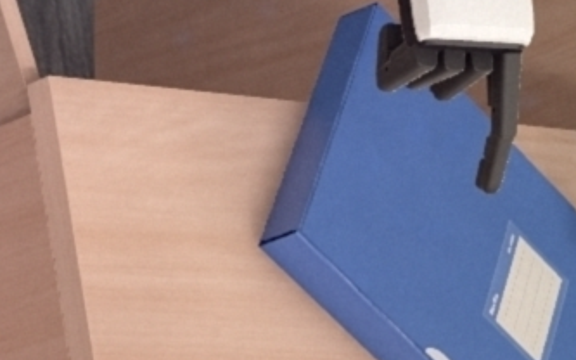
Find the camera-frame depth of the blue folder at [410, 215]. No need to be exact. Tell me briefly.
Estimated at 8 feet.
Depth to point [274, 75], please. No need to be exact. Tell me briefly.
I'd say 11 feet.
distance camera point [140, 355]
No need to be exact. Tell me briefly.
Roughly 7 feet.
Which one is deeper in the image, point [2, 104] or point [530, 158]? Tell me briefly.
I'd go with point [530, 158].
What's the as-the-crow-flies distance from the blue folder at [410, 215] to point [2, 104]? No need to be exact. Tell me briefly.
Somewhere around 1 foot.
